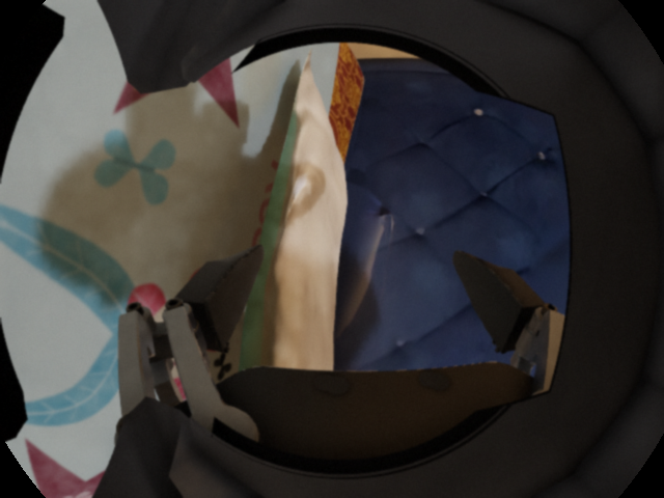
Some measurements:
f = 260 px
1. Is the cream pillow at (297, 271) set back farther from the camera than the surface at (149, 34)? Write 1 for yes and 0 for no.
1
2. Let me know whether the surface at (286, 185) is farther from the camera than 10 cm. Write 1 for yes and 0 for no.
1
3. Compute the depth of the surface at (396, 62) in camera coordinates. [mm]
803 mm
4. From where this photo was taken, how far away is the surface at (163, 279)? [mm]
210 mm
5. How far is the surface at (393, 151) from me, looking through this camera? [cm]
71.2 cm
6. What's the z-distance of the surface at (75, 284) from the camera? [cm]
12.6 cm
